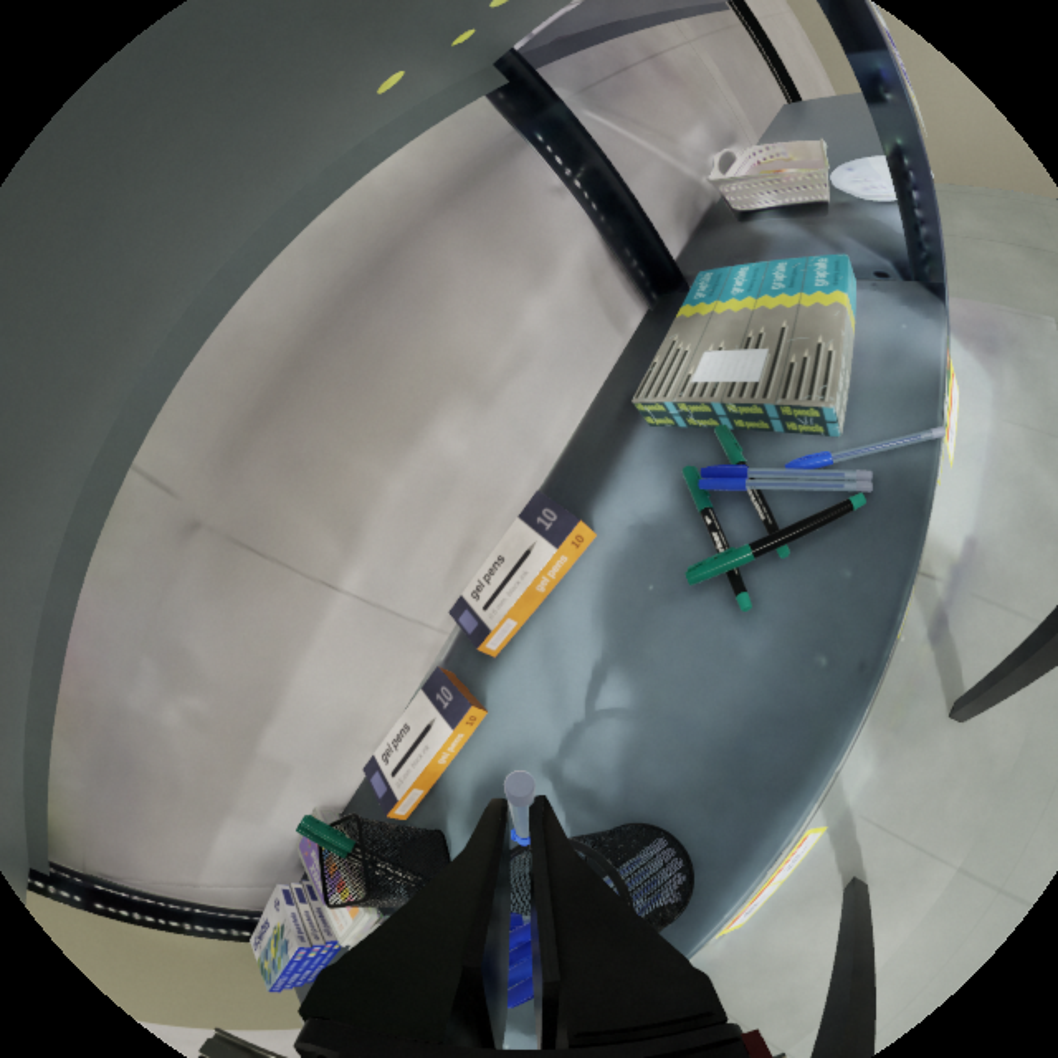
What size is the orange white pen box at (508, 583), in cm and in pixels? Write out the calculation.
Physical size ~ 15.6 cm
Edges: (466, 635), (568, 511)
Size in the image = sqrt((568 - 466)**2 + (635 - 511)**2) = 161 px
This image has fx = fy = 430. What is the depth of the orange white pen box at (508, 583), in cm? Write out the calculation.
Depth = focal length * physical size / size in the image = 430 * 15.6 / 161 = 41.7 cm
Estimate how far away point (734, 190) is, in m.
0.453
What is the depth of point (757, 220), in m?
0.485
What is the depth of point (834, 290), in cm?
29.4
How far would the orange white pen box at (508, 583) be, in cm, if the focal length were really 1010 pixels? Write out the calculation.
Depth = focal length * physical size / size in the image = 1010 * 15.6 / 161 = 97.9 cm
